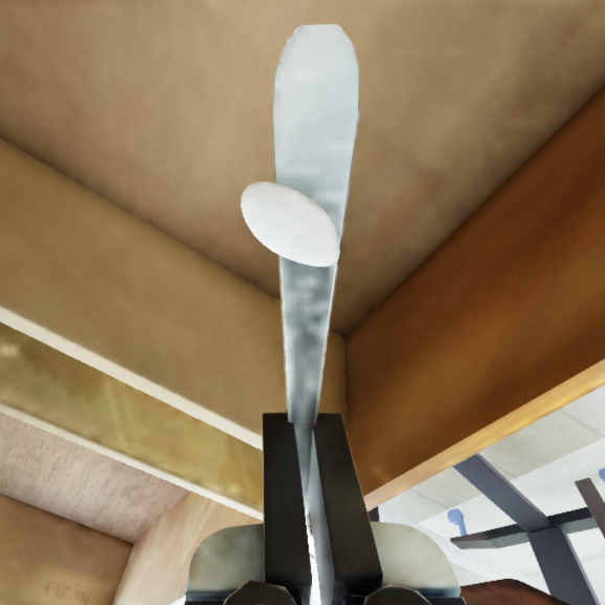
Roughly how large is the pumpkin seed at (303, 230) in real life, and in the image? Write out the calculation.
Actual span ~ 1.9 cm
Edges: (241, 199), (339, 248)
Span in pixels = sqrt((339 - 241)**2 + (248 - 199)**2) = 110 px
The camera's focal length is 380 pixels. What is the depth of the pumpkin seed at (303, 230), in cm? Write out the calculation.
Distance = focal length * actual span / span in pixels = 380 * 1.9 / 110 = 6.6 cm
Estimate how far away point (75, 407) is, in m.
0.252
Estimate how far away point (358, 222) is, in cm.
25.3
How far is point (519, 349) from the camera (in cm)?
15.7
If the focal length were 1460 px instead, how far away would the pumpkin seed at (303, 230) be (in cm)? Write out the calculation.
Distance = focal length * actual span / span in pixels = 1460 * 1.9 / 110 = 25.2 cm
